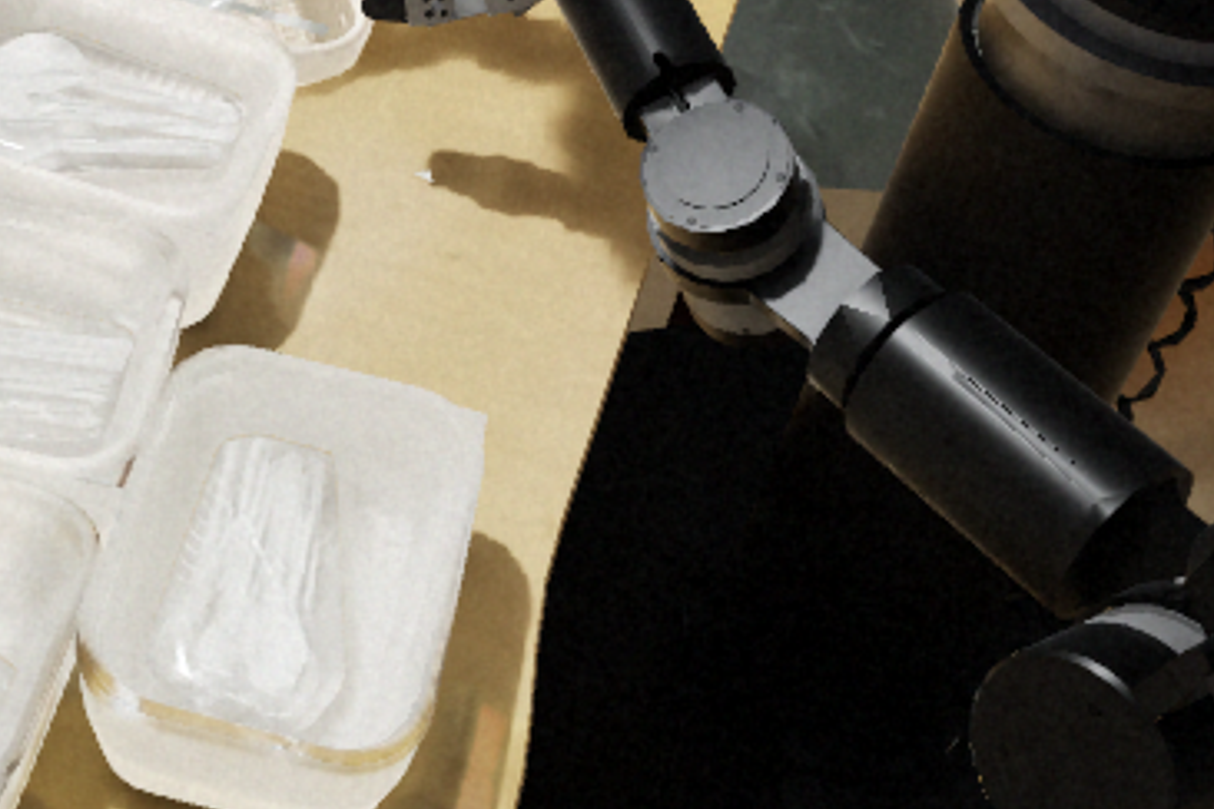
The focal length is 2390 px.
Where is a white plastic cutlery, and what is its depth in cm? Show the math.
Location: (253, 608)
Opposite edges: (176, 558), (340, 602)
Size in pixels = √((340 − 176)² + (602 − 558)²) = 170 px
True size ≈ 7.2 cm
Depth = focal length × true size ÷ size in pixels = 2390 × 7.2 ÷ 170 = 101.2 cm
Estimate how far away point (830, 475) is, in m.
1.361
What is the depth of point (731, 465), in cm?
165.8
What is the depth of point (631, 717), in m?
1.505
